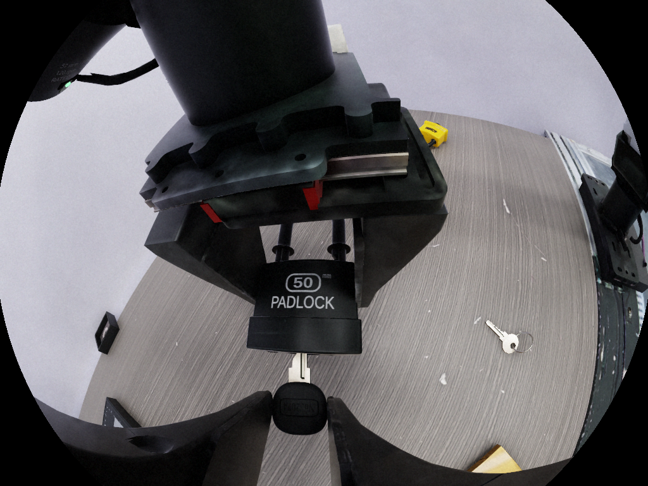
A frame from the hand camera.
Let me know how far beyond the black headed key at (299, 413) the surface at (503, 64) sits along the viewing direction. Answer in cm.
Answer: 17.7 cm, approximately.
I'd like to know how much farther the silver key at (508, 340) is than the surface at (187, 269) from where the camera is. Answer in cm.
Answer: Around 6.2 cm, I think.
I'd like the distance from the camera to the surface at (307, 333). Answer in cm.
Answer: About 9.6 cm from the camera.
